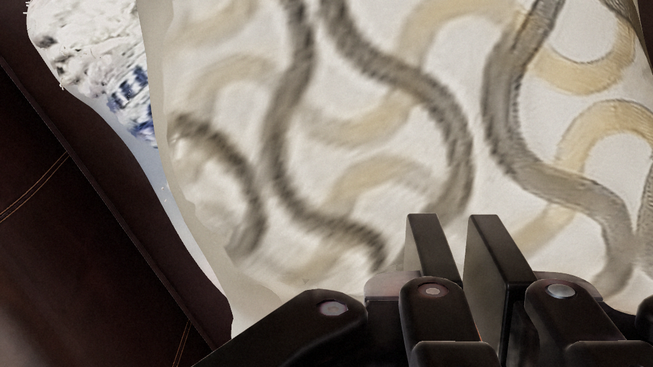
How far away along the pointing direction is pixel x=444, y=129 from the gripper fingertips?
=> I'd say 0.278 m.
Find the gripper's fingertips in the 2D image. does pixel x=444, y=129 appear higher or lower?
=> In the 2D image, pixel x=444, y=129 appears higher than the gripper's fingertips.
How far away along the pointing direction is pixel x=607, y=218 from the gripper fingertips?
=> I'd say 0.251 m.
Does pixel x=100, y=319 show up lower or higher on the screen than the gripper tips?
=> In the photo, pixel x=100, y=319 appears lower than the gripper tips.
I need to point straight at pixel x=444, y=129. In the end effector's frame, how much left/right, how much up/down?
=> It's 0.048 m right and 0.050 m down.
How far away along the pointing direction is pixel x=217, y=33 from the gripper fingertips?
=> I'd say 0.345 m.
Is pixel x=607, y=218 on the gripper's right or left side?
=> Right, as far as I can tell.
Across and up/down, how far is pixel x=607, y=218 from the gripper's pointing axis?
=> Shift 0.150 m right and 0.101 m down.
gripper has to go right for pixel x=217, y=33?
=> nope
